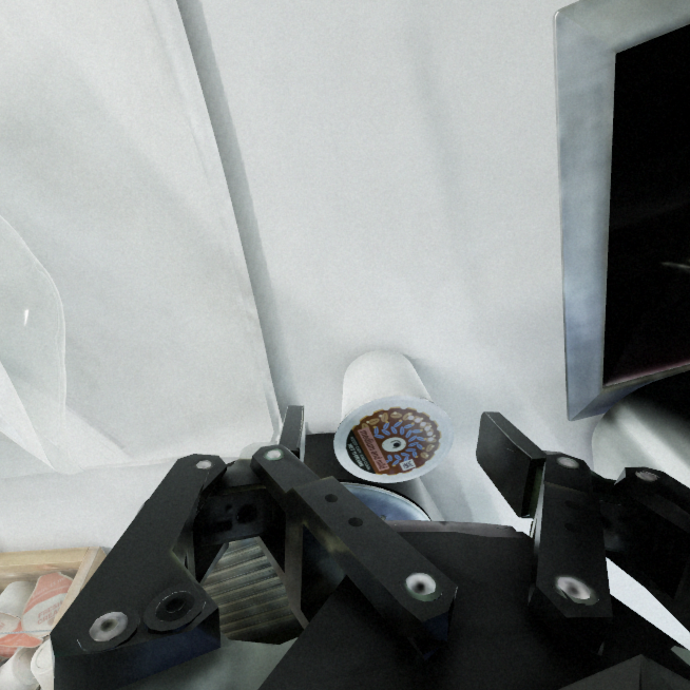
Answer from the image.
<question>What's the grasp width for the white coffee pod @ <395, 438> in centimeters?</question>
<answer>Approximately 4.8 centimetres.</answer>
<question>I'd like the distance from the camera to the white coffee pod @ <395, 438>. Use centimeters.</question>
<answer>Approximately 16.9 centimetres.</answer>
